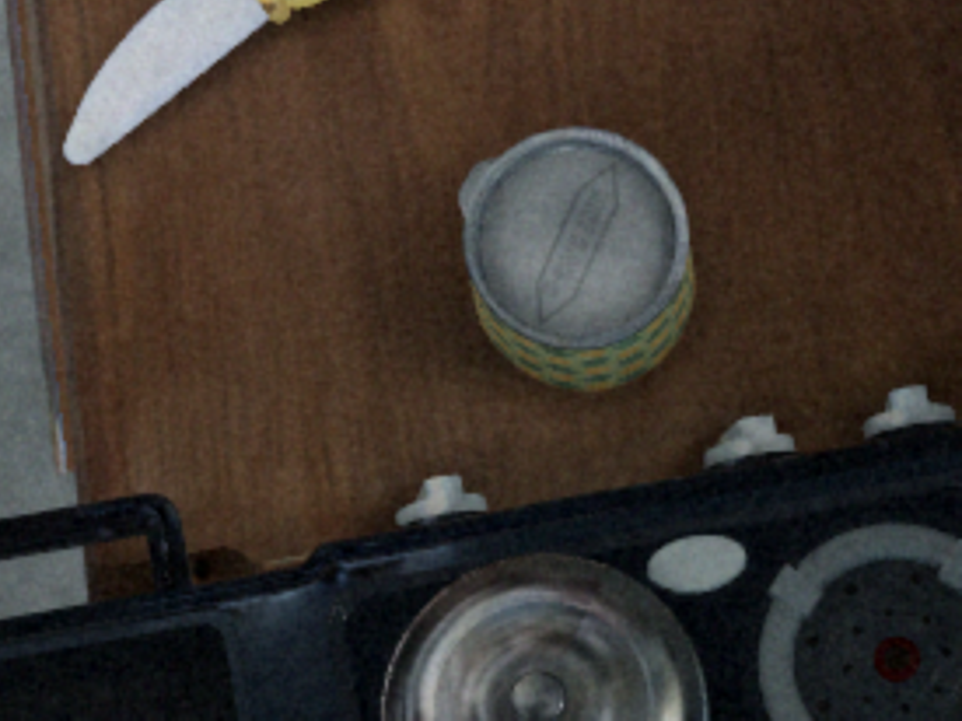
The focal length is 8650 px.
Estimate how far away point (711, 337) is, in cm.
260.1
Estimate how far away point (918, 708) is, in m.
2.515
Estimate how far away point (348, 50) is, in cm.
264.4
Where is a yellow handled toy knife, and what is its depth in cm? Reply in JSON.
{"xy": [148, 64], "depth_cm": 264.5}
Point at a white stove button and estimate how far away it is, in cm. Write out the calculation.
Pixel: (673, 565)
Opposite edges: (647, 565), (744, 565)
Apparent size = 744 - 647 = 97 px
Actual size ≈ 2.8 cm
Distance = focal length × actual size / apparent size = 8650 × 2.8 / 97 = 249.7 cm
